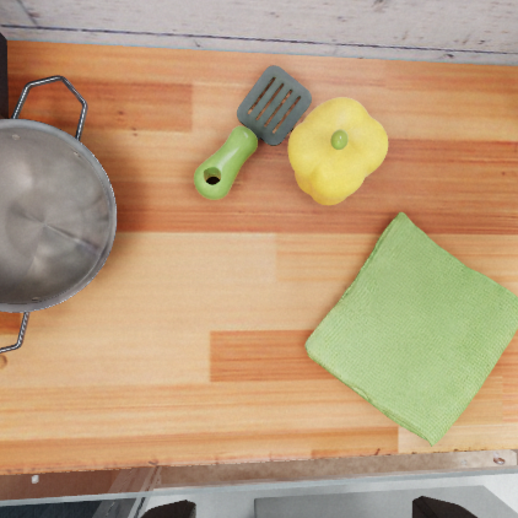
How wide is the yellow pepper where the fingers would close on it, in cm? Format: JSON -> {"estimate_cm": 5.6}
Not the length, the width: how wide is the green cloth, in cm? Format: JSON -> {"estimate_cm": 10.5}
